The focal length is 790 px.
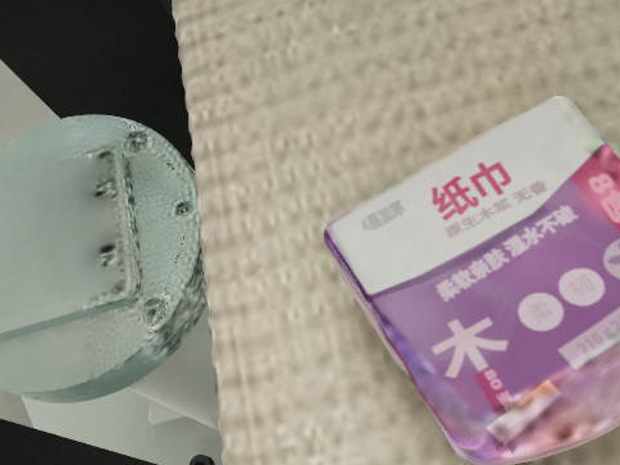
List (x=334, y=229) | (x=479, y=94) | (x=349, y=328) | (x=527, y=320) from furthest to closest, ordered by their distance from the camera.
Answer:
(x=479, y=94) → (x=349, y=328) → (x=334, y=229) → (x=527, y=320)

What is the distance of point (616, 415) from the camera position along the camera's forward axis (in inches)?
7.05

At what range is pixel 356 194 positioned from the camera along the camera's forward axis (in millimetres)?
252

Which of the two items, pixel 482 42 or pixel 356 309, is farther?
pixel 482 42

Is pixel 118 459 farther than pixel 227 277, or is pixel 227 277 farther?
pixel 118 459

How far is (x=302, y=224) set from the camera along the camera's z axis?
0.252 metres

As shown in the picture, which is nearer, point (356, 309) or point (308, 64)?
point (356, 309)

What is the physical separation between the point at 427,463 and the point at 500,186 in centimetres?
7.9

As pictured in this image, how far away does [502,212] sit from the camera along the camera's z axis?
189 mm

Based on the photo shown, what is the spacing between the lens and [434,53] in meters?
0.266

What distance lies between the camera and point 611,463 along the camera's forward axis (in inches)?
7.98

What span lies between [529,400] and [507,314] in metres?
0.020

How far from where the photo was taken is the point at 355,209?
20.1cm

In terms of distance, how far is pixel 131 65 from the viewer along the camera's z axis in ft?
2.218

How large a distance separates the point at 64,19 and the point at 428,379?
0.525 m

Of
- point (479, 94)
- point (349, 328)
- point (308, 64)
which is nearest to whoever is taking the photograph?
point (349, 328)

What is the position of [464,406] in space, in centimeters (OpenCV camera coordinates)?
(3.5, 3.9, 17.4)

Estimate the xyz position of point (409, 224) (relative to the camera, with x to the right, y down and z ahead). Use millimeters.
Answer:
(25, -2, 195)

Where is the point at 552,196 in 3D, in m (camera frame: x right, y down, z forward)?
(0.059, -0.009, 0.188)

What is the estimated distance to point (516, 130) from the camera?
199 millimetres

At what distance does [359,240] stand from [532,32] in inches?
4.39

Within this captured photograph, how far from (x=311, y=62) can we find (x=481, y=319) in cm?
13.0
